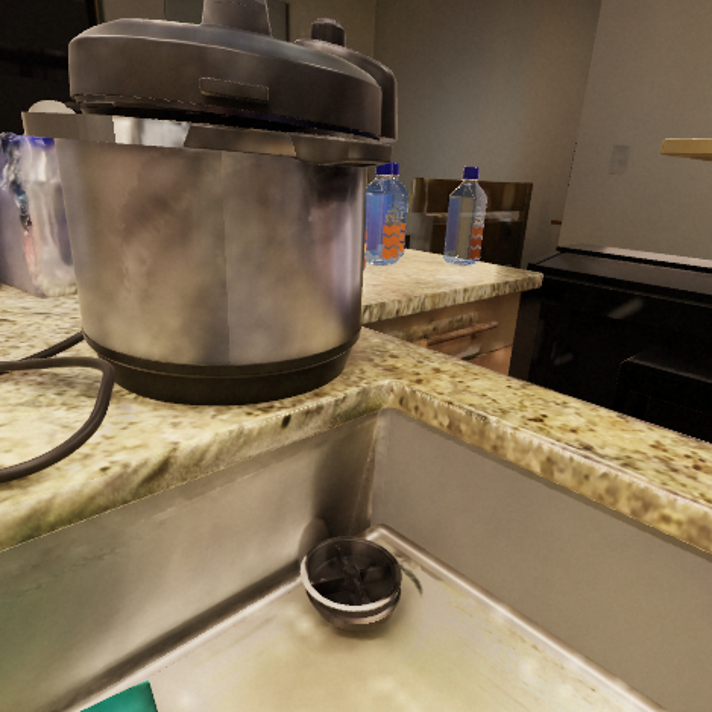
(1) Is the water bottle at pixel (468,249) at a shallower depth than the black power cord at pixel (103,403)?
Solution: No
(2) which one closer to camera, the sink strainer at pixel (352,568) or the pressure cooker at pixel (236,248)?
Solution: pressure cooker
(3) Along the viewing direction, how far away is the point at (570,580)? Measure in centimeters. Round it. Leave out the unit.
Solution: 37
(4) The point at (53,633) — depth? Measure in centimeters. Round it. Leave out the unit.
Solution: 31
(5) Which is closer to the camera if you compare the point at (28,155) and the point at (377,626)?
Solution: point at (377,626)
